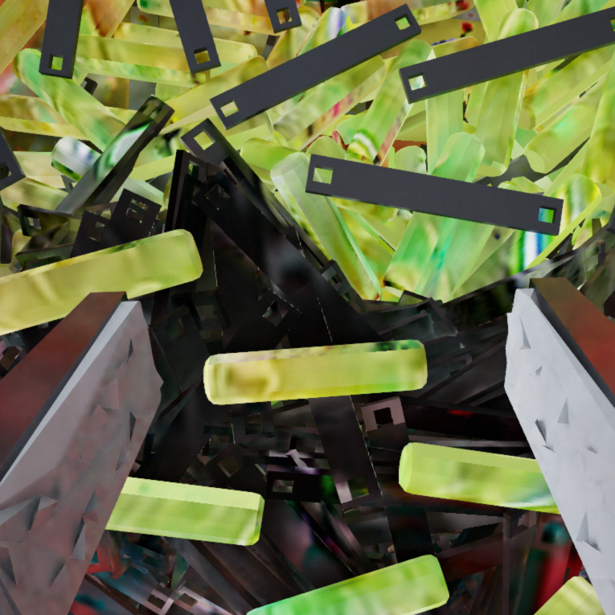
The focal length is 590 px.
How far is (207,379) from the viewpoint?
0.10 metres

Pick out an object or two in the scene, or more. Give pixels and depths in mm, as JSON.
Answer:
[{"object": "translucent yellow-green bar", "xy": [375, 358], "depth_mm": 99}]

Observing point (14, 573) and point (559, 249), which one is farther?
point (559, 249)

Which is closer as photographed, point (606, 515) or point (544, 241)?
point (606, 515)

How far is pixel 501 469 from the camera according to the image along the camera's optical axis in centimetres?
10.0

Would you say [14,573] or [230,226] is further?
[230,226]

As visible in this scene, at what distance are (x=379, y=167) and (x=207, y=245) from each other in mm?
38

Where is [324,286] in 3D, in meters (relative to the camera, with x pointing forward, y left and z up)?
(0.111, -0.003, 0.004)

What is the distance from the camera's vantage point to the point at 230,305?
4.52 inches

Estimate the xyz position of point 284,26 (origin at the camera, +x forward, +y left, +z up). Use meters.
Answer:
(0.156, 0.005, 0.072)

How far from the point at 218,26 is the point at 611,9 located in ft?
0.34

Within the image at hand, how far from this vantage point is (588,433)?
0.05 m

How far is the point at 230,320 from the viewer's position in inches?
4.49

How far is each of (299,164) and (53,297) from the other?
2.06 inches

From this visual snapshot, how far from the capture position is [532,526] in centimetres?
10.8

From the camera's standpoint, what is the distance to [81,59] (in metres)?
0.16

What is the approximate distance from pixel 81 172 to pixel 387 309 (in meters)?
0.08

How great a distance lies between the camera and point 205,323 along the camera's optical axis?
111 mm
